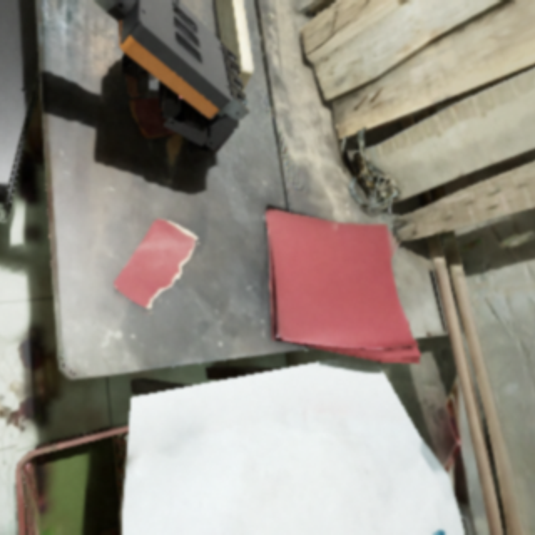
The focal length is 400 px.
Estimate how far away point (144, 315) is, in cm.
52.5
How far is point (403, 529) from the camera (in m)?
0.760
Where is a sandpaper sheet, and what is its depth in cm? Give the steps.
Pixel: (313, 273)
Edges: (337, 222), (348, 347)
Apparent size = √((348 - 337)² + (347 - 222)²) = 125 px
Actual size ≈ 21.8 cm
Distance from the camera = focal length · actual size / apparent size = 400 · 21.8 / 125 = 69.8 cm
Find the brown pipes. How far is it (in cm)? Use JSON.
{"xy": [495, 432], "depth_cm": 82.1}
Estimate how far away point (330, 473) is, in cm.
70.2
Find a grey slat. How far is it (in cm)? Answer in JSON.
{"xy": [517, 119], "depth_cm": 61.0}
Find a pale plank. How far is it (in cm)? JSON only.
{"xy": [393, 37], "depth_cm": 67.5}
